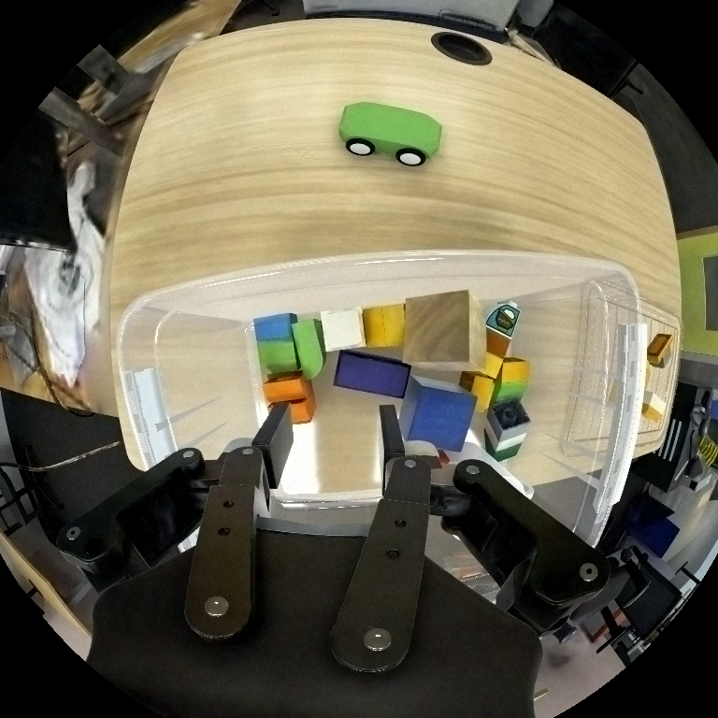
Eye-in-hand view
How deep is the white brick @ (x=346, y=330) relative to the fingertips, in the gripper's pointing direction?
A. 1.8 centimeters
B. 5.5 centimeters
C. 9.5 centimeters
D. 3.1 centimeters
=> C
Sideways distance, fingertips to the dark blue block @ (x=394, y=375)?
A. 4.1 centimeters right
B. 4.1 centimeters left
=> A
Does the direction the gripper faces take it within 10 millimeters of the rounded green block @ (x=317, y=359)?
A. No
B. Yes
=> A
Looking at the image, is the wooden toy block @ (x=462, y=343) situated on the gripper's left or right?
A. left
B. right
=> B
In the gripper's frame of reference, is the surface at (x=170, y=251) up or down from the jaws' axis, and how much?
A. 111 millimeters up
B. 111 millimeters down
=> A
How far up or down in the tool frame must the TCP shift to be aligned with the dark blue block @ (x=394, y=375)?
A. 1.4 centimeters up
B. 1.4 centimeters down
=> B
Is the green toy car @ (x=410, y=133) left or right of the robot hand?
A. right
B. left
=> A
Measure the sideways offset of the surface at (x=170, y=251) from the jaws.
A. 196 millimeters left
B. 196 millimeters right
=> A
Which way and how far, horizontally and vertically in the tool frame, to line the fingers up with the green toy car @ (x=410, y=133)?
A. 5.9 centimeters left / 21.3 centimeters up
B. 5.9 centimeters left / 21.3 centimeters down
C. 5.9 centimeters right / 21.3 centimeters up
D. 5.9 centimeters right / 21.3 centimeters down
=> C
